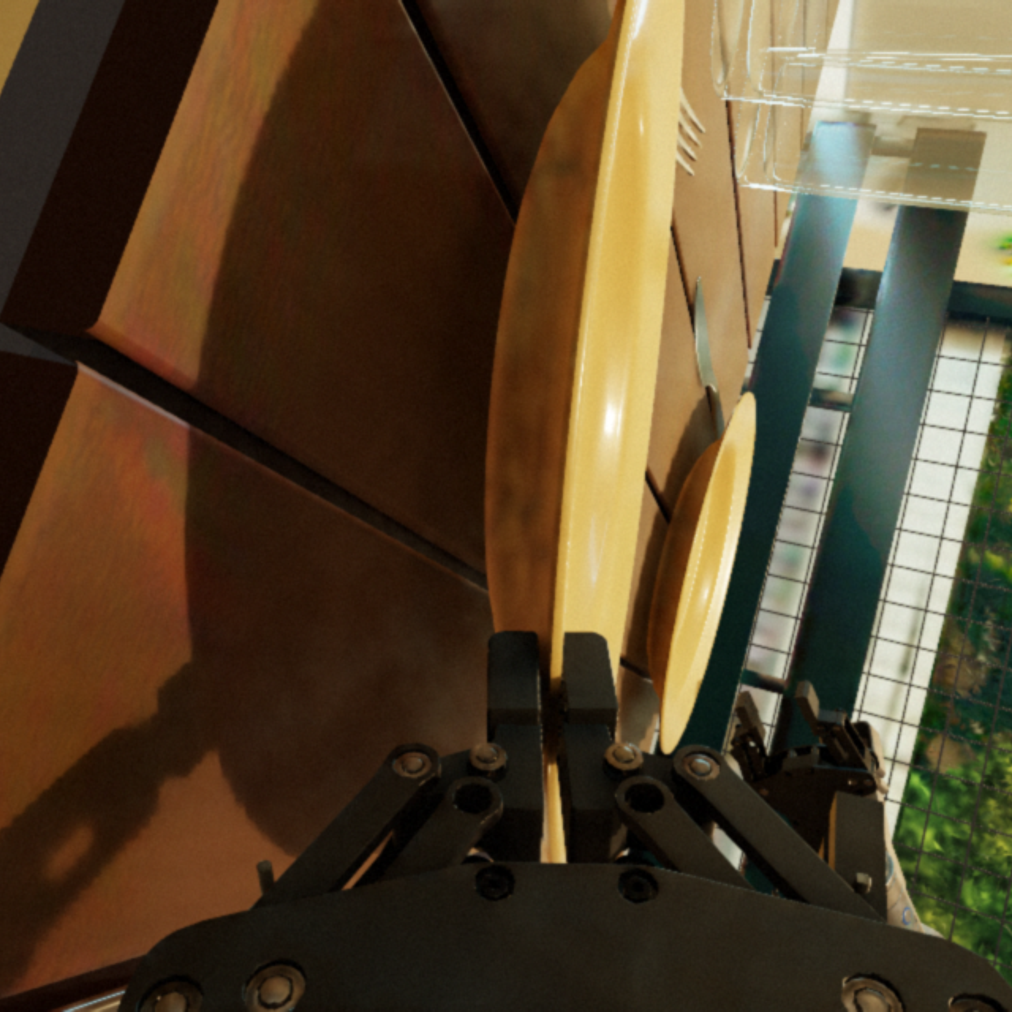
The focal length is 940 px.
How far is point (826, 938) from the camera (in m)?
0.101
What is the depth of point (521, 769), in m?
0.130
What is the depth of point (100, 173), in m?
0.127
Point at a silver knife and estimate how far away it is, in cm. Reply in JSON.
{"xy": [709, 377], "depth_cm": 54.4}
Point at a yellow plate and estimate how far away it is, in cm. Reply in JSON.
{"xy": [696, 555], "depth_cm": 64.4}
